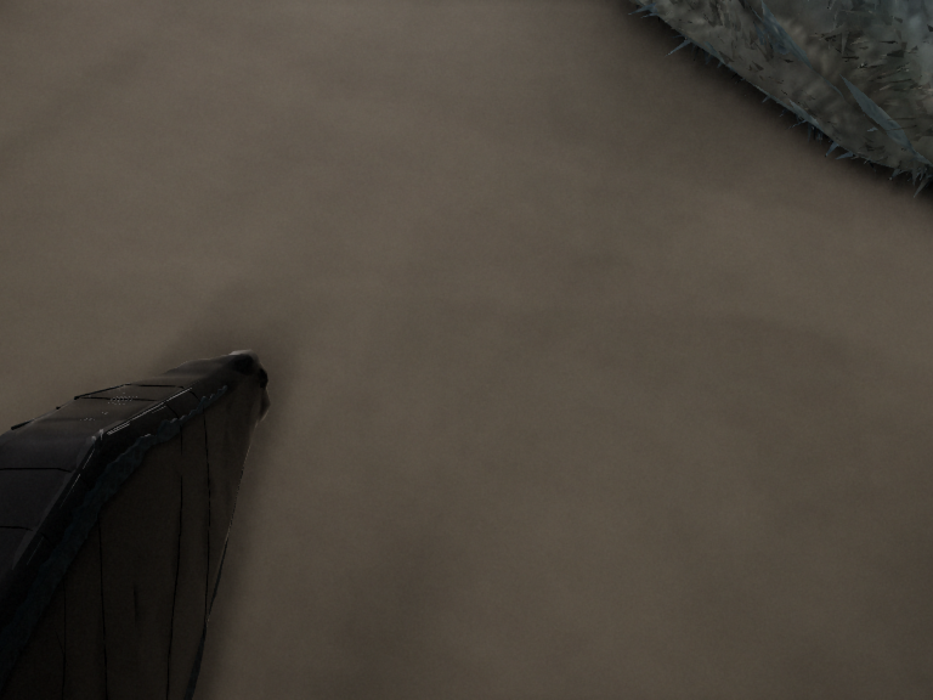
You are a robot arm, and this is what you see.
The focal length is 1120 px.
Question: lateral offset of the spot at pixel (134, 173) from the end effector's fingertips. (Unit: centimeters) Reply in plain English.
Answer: The lateral offset of the spot at pixel (134, 173) from the gripper fingertips is 6.7 centimeters to the left.

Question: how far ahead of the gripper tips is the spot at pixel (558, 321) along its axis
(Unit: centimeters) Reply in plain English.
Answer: The approach depth from the fingertips to the spot at pixel (558, 321) is about 1.8 centimeters.

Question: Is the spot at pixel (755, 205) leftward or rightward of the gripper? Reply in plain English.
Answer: Relative to my fingers, the spot at pixel (755, 205) is on my right.

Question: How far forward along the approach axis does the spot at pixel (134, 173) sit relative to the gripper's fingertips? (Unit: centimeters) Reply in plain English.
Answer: Along the gripper's pointing direction, the spot at pixel (134, 173) lies ahead of the fingertips by 4.4 centimeters.

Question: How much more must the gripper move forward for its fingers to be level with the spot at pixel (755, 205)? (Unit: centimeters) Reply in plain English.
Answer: Only counting the approach direction, the spot at pixel (755, 205) is forward of the fingertip plane by 3.4 centimeters.

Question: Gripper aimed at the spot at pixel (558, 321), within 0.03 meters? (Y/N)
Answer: Y

